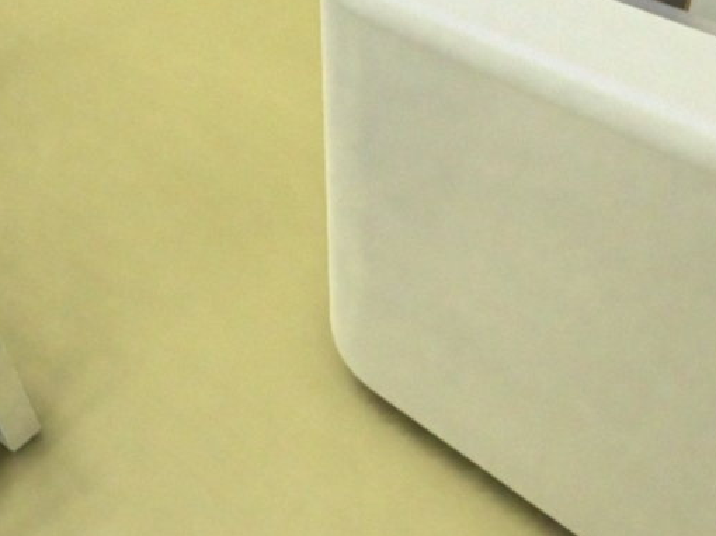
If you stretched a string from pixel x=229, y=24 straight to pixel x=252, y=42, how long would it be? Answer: 22 mm
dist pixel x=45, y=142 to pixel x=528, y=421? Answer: 272 mm
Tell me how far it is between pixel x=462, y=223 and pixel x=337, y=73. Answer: 49 mm
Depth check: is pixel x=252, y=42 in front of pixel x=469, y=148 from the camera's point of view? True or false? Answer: false
